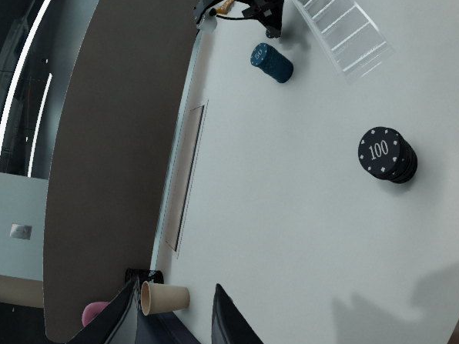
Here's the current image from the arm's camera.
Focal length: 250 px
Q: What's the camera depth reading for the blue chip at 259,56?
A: approx. 12.1 inches
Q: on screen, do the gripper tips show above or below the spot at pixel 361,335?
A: above
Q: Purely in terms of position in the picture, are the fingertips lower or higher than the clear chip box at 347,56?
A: lower
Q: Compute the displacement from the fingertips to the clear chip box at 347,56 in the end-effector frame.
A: right: 7.4 inches; up: 5.5 inches; forward: 7.7 inches
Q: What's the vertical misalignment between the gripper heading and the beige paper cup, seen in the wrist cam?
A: down: 12.0 inches
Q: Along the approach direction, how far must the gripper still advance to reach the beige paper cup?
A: approx. 11.0 inches
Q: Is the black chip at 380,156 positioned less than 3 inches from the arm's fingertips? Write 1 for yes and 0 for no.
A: 0
